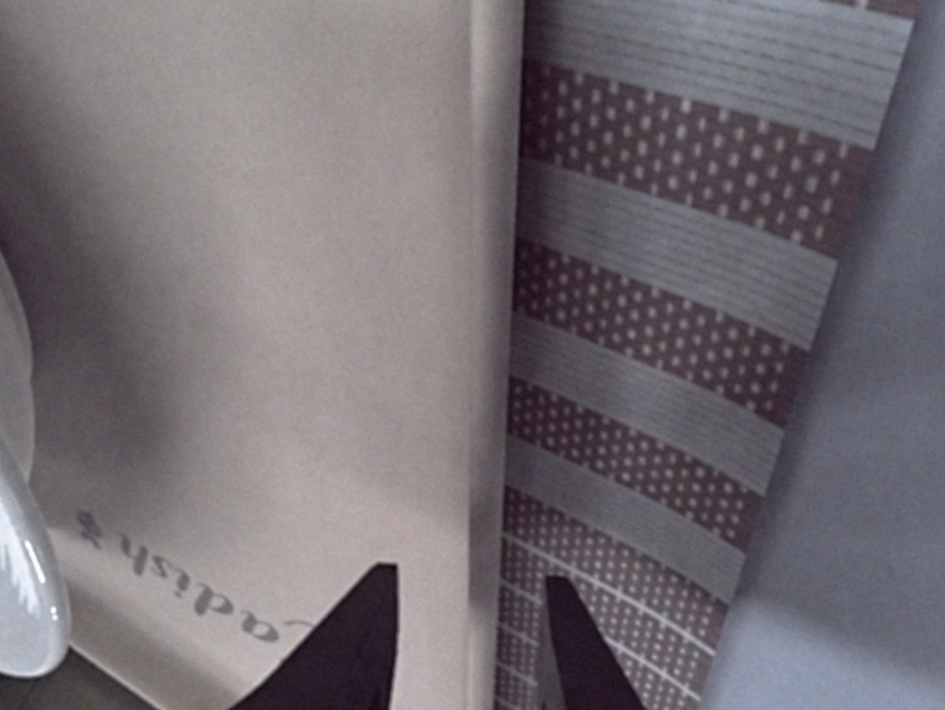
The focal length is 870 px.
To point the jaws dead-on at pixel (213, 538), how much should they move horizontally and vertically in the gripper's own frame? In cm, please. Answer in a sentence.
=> It's 6.1 cm to the left and 4.2 cm down in the gripper's frame.
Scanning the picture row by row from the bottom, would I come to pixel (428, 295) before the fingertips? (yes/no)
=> No.
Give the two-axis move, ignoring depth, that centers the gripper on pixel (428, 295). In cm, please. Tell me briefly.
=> Go 0.6 cm to the left and 3.8 cm up.
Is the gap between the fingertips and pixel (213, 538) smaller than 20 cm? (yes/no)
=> yes
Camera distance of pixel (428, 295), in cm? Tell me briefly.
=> Maybe 11.1 cm.
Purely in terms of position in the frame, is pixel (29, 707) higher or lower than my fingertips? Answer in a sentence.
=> Pixel (29, 707) is lower in the frame.
